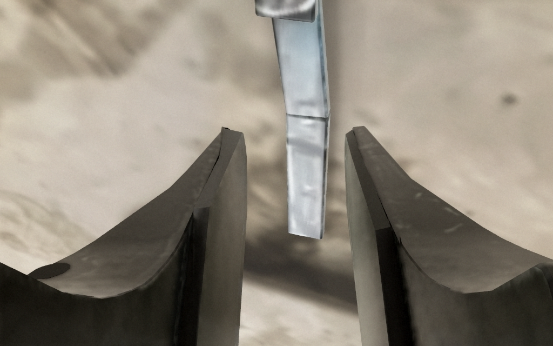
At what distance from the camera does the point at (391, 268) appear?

about 8.8 cm

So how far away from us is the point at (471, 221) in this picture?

about 8.9 cm

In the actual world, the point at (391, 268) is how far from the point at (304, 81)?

about 7.9 cm

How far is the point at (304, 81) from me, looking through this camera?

about 15.8 cm

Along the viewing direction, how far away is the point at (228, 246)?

about 11.9 cm

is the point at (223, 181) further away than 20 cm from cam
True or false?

false

